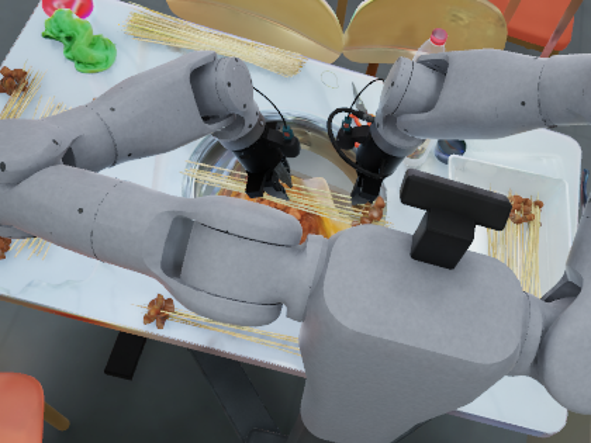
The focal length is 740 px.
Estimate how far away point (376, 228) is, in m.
0.779
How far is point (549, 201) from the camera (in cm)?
155.7
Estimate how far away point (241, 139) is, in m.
1.094
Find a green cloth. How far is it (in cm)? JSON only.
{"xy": [69, 26], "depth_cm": 145.1}
